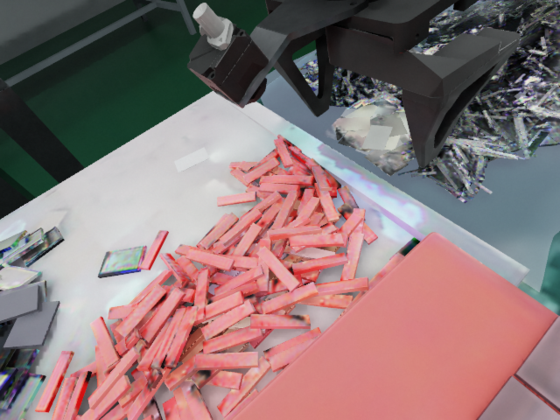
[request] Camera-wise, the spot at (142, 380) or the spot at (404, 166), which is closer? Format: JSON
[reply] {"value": "spot at (142, 380)"}
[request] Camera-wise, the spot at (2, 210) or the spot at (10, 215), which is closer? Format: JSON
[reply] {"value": "spot at (10, 215)"}
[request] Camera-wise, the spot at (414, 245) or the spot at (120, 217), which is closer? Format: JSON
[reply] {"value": "spot at (414, 245)"}
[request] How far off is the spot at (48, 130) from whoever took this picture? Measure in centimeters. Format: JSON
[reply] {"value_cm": 50.1}
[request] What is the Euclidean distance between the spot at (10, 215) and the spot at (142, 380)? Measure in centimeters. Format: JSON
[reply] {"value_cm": 22.1}
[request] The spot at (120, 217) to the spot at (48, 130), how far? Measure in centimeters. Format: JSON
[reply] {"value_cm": 35.9}
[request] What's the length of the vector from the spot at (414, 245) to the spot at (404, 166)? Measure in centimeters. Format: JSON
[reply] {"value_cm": 7.7}
